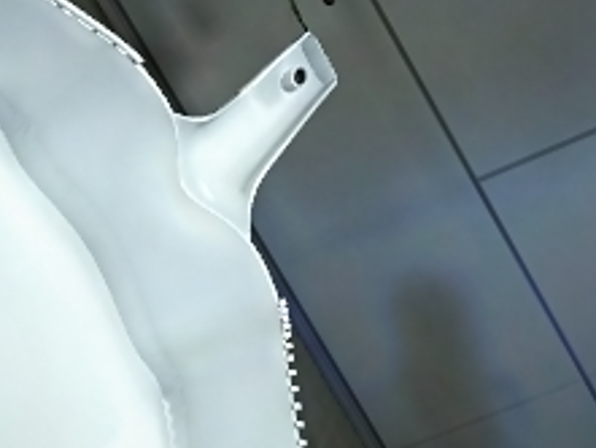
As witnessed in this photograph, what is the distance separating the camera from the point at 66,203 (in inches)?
21.63

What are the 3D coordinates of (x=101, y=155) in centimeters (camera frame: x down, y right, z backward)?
(-2.6, -7.5, -54.4)

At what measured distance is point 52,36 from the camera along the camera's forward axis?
20.40 inches

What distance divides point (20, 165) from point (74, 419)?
0.099 m

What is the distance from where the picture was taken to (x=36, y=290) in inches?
20.47

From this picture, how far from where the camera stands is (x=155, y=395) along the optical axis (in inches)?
22.17

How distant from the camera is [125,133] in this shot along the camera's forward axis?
1.776 feet

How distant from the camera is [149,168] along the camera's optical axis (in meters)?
0.552

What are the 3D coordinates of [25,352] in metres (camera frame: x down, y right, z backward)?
(0.045, -0.095, -0.501)

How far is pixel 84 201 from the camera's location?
55.1 cm

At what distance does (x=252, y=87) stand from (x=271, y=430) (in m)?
0.143

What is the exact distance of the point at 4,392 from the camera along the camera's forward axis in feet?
1.583

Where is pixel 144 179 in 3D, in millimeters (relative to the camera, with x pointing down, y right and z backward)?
(-17, -59, -553)

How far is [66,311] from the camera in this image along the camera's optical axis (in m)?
0.531

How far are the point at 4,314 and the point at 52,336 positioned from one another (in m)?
0.026
